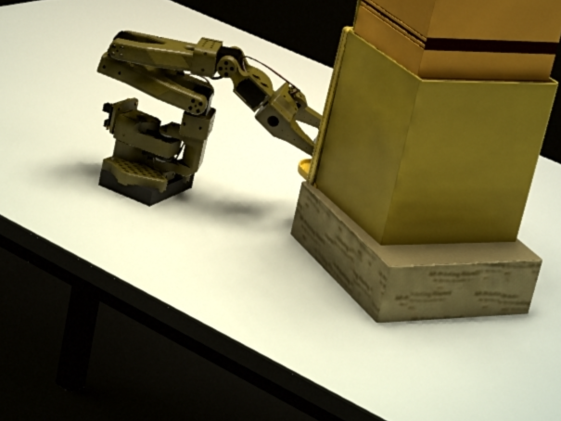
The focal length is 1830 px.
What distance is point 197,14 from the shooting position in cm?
304.4

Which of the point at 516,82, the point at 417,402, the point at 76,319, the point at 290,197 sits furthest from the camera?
the point at 76,319

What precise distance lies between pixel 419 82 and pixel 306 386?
1.196 feet

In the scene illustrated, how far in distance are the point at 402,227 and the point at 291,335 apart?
19.9 centimetres

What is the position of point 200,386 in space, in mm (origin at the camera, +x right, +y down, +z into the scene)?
(-150, 331, 3445)

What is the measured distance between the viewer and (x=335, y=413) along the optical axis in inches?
75.04

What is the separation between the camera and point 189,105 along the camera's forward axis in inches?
87.54

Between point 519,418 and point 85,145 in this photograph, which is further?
point 85,145

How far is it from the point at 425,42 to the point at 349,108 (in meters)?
0.17

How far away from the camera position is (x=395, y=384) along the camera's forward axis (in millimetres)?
1945

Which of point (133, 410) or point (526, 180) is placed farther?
point (133, 410)

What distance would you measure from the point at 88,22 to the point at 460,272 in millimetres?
1008

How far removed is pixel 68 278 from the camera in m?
2.16

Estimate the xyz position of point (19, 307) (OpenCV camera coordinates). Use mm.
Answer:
(-514, 191, 3595)

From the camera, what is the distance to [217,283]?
209.0cm

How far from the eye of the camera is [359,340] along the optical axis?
202.5cm

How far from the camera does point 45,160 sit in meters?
2.33
